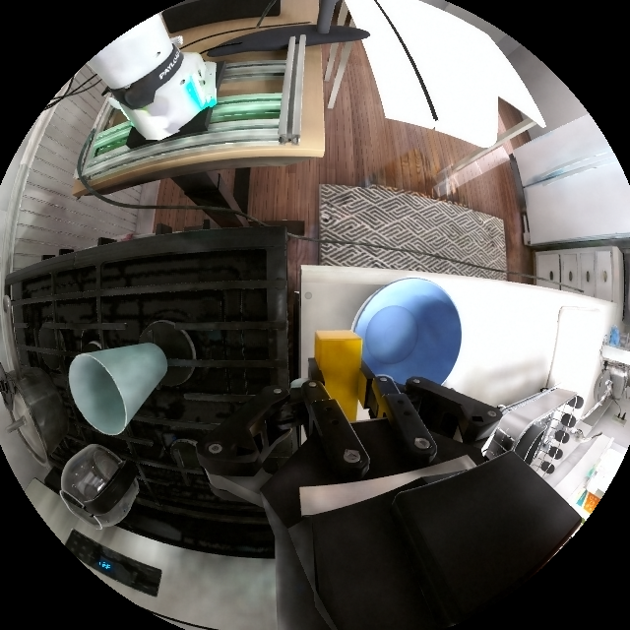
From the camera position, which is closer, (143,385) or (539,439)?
(143,385)

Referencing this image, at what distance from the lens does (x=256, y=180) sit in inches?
44.40

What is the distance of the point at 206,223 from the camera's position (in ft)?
1.105

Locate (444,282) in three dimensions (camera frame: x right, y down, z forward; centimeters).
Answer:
(21.7, -5.5, 35.0)

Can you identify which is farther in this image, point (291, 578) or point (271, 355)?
point (271, 355)

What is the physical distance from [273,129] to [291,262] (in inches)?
35.52

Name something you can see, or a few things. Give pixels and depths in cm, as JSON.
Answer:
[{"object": "light green cup", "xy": [104, 396], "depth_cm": 18.9}, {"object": "dish rack", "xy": [530, 427], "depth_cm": 27.8}, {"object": "white desk", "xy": [438, 95], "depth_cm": 39.4}, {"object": "clear glass coffee pot", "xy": [95, 464], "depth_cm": 21.8}, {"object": "stove grate", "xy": [276, 236], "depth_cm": 27.8}]

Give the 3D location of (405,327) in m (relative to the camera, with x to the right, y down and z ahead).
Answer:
(0.139, 0.019, 0.343)

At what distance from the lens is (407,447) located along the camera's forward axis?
67 mm

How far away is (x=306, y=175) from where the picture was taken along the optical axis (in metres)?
1.156

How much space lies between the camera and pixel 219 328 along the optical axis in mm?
281

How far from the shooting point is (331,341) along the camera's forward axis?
140 millimetres

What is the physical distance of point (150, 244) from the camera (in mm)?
257

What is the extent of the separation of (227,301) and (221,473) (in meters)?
0.283

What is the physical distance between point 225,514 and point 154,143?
2.420 ft

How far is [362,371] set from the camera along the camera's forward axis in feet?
0.460

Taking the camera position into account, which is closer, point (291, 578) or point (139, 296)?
point (291, 578)

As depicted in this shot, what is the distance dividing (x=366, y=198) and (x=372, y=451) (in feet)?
4.476
